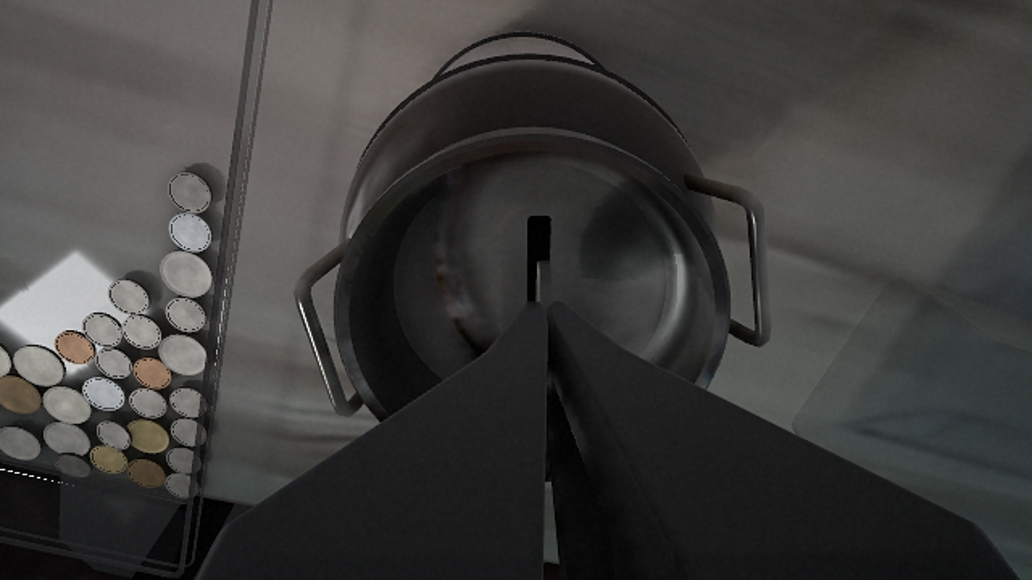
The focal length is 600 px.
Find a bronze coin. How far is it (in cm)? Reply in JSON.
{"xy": [139, 474], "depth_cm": 33.5}
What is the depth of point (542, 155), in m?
0.12
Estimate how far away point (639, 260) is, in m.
0.13
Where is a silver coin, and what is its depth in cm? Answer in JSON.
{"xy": [137, 329], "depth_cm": 29.5}
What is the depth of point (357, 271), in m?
0.11
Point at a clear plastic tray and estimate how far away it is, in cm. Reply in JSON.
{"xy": [86, 86], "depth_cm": 24.7}
